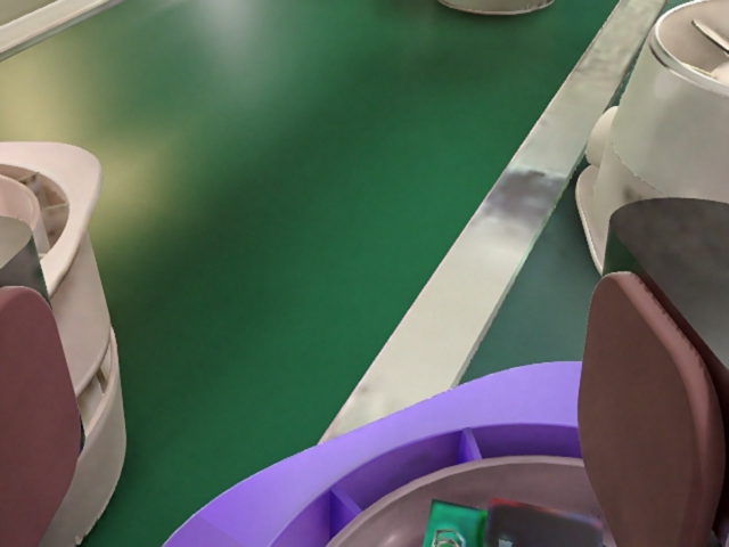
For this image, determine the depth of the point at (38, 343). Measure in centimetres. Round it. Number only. 9
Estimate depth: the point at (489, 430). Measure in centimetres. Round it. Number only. 16
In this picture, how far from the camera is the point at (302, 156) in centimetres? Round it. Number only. 45
